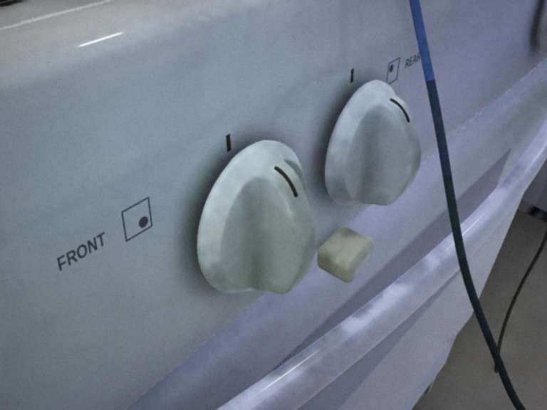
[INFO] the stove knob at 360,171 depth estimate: 9.3 inches
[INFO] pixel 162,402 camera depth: 9.6 inches
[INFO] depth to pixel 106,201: 6.0 inches
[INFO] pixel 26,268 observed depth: 5.5 inches
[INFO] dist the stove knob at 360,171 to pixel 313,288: 4.1 inches
